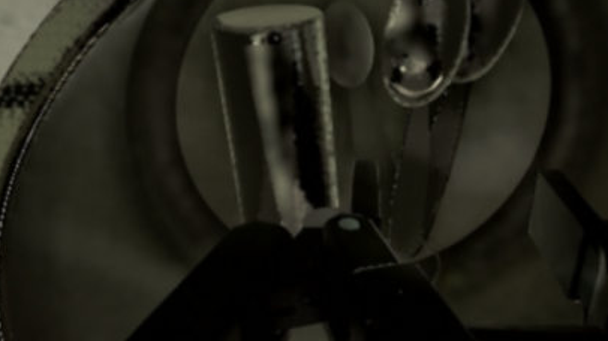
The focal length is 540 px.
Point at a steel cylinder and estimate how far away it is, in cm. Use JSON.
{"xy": [273, 91], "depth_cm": 14.5}
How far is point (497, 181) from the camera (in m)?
0.210
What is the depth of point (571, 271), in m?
0.135
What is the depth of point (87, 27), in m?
0.069
